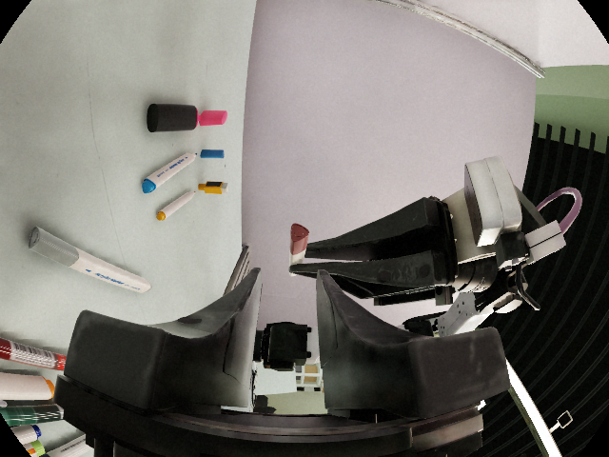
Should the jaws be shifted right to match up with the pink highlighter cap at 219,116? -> No.
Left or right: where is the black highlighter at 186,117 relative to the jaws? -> Left!
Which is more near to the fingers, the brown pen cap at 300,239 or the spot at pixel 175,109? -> The answer is the brown pen cap at 300,239.
